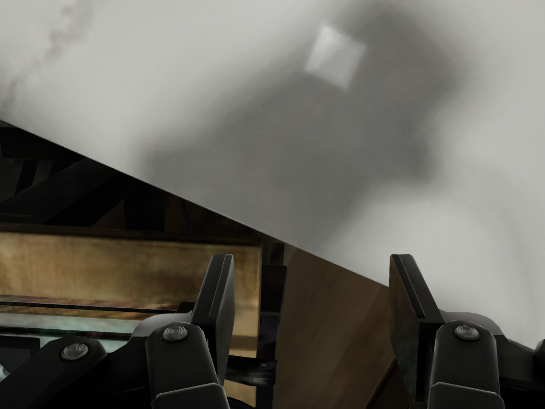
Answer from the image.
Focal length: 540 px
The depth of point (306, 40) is 27.2cm.
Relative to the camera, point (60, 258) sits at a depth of 53.6cm.
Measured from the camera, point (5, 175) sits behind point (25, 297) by 73.0cm.
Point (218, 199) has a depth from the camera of 30.2cm.
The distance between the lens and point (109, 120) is 29.2cm.
